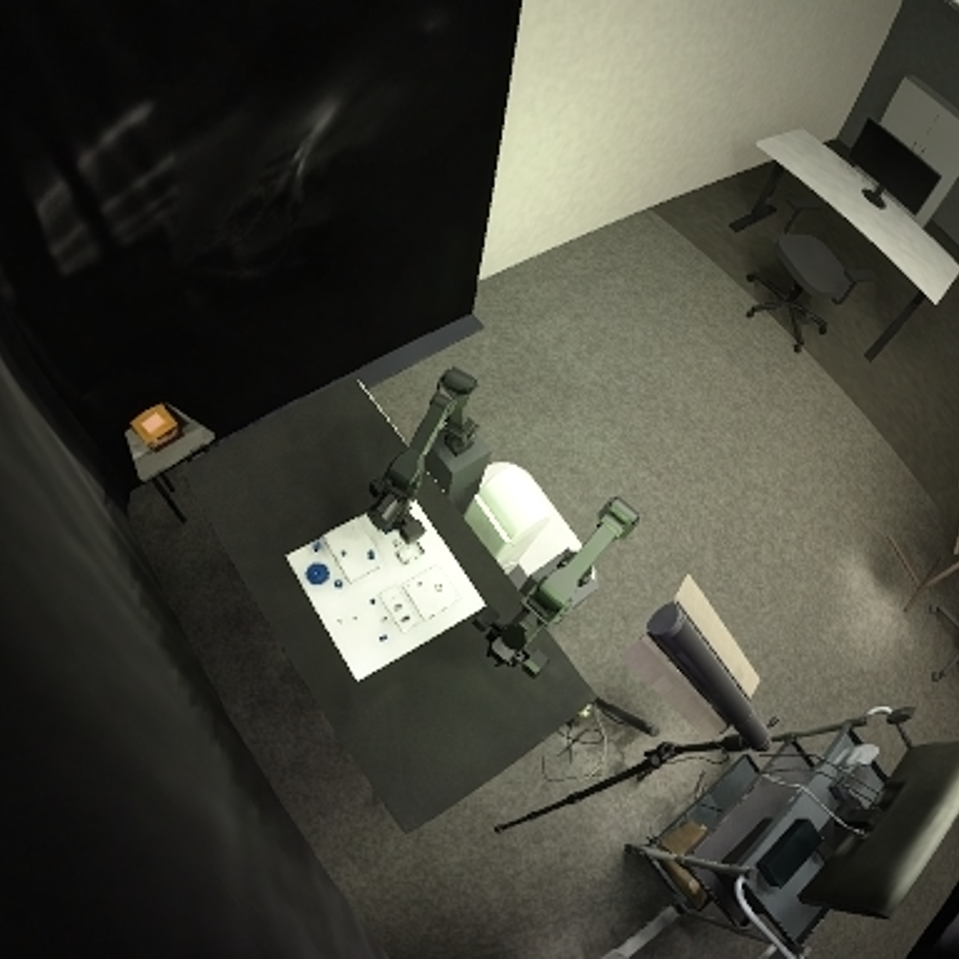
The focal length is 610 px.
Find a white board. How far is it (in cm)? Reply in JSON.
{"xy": [405, 573], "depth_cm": 159.7}
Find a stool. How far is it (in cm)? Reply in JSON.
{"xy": [193, 433], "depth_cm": 221.6}
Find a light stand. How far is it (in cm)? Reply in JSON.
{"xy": [727, 693], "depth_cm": 77.2}
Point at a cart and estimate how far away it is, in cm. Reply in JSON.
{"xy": [755, 792], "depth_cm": 163.0}
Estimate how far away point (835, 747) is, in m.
1.363
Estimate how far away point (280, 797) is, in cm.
208.4
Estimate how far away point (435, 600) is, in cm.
155.5
